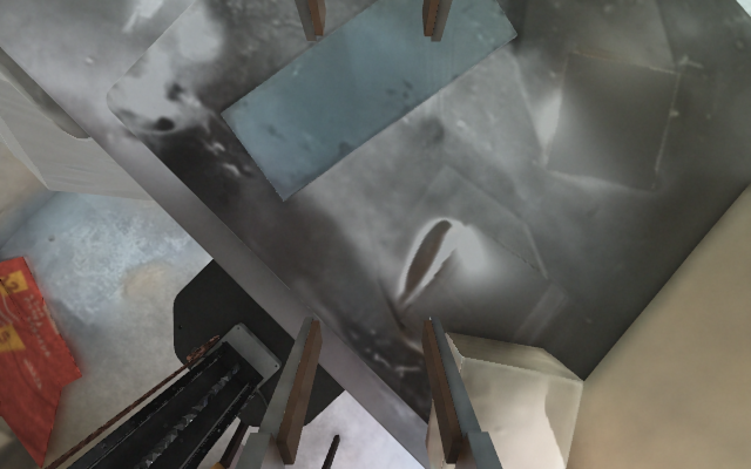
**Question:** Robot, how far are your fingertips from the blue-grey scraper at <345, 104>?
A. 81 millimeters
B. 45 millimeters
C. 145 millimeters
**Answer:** C.

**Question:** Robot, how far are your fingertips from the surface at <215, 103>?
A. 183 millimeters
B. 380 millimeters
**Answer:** A.

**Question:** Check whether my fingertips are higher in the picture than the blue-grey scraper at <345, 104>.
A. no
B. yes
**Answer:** A.

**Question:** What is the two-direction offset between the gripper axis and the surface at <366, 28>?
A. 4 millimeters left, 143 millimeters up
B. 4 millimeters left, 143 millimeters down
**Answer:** A.

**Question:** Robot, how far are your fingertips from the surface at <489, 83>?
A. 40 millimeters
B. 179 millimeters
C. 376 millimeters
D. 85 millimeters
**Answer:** B.

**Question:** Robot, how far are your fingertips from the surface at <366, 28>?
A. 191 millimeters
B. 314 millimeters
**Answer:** A.

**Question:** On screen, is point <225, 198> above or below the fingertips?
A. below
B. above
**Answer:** B.

